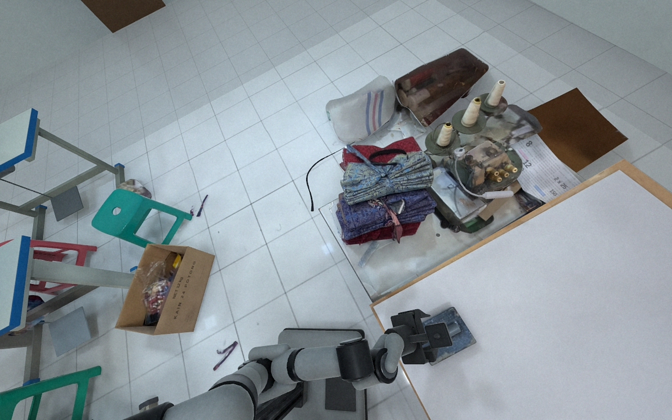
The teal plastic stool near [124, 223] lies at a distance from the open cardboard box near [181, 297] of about 0.6 m.
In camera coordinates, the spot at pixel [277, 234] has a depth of 1.8 m.
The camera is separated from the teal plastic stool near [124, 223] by 1.6 m.
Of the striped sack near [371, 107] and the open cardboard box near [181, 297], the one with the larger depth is the striped sack.
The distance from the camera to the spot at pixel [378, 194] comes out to 0.8 m.
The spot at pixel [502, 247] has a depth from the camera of 0.8 m.
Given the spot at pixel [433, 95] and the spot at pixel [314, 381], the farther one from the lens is the spot at pixel [433, 95].
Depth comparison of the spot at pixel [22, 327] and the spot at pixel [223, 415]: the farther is the spot at pixel [22, 327].
